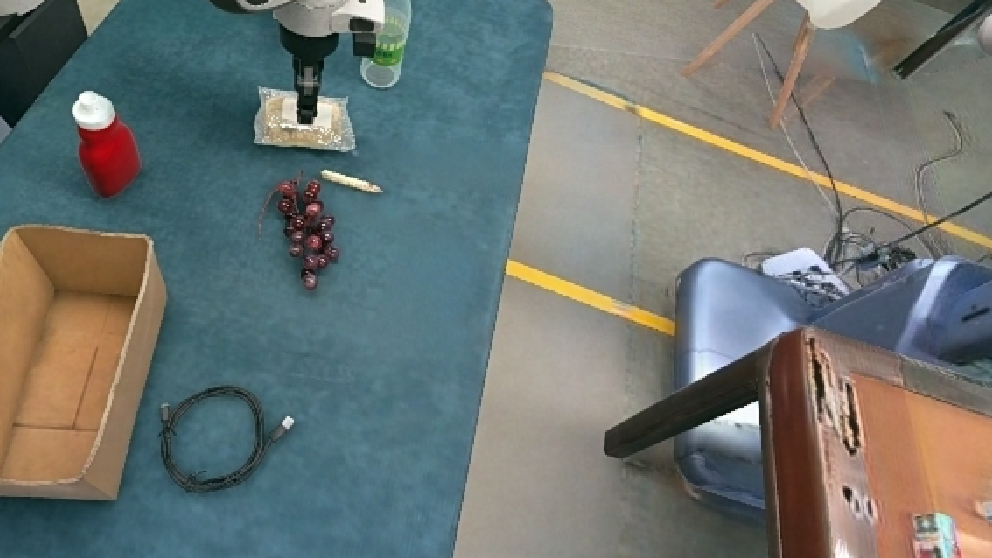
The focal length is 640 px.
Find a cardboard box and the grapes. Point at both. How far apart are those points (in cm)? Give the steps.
Cardboard box: at (9, 401), depth ≈ 67.0 cm
Grapes: at (294, 217), depth ≈ 85.0 cm
Difference in the image plane ≈ 31.4 cm
Depth difference = 85.0 − 67.0 = 18.0 cm
Total distance = √(difference in the image plane² + depth difference²) = √(31.4² + 18.0²) = 36.2 cm
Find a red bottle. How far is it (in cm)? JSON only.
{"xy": [98, 149], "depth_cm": 76.9}
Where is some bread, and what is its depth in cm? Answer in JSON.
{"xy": [335, 123], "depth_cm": 94.5}
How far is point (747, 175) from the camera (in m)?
2.238
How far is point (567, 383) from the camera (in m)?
1.662
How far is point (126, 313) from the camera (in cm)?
76.9
